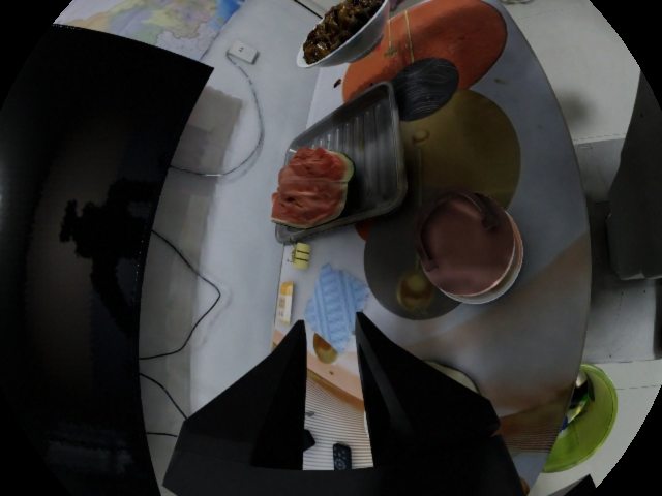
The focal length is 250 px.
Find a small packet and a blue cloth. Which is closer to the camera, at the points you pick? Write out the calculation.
Small packet: at (288, 293), depth ≈ 52.6 cm
Blue cloth: at (335, 310), depth ≈ 42.5 cm
Comparison: 42.5 < 52.6
Closer to the camera: blue cloth
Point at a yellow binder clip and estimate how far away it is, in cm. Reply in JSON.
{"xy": [297, 258], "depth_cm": 49.6}
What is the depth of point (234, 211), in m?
0.660
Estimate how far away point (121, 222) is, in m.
0.360
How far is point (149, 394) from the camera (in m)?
0.436
